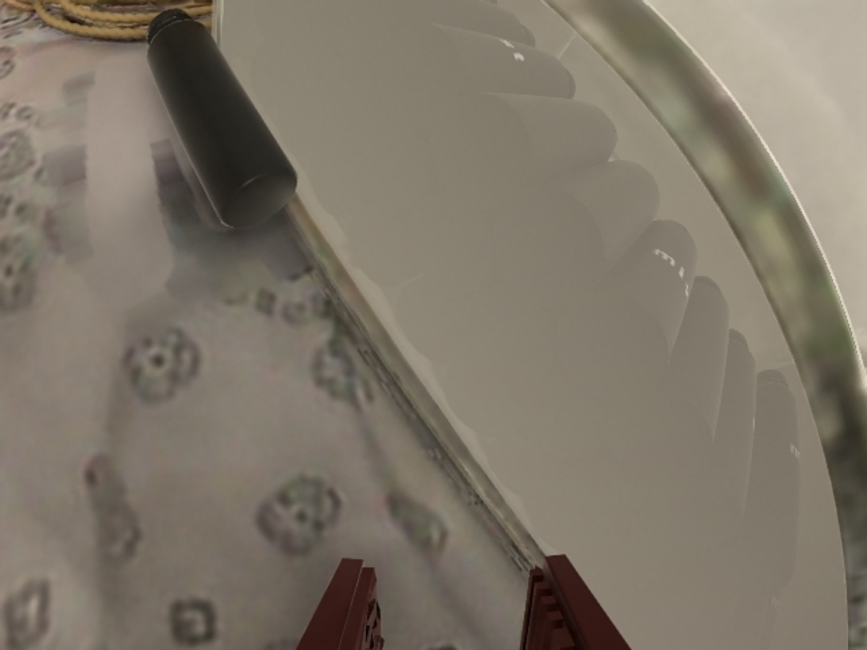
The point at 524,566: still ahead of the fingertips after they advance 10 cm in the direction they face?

No

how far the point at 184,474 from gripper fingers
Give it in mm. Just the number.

61

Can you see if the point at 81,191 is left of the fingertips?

Yes

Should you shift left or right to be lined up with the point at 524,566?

right

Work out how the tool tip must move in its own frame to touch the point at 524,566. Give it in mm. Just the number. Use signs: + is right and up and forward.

[25, -24, 49]

